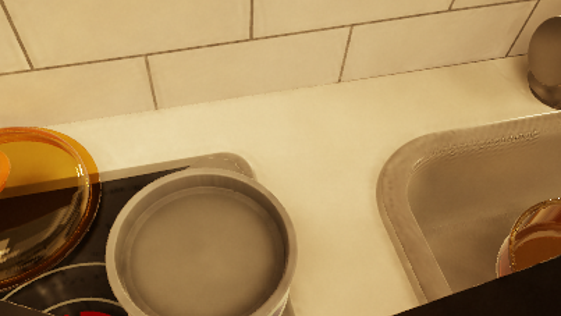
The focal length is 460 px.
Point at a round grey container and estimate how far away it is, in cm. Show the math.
Position in the image: (184, 280)
Edges: (128, 315), (285, 208)
Apparent span = √((285 - 128)² + (315 - 208)²) = 190 px
Physical span ≈ 6.4 cm
Distance = focal length · physical span / apparent span = 460 · 6.4 / 190 = 15.5 cm
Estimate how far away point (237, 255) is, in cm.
16.4
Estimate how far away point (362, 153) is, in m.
0.22
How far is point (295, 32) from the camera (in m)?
0.22
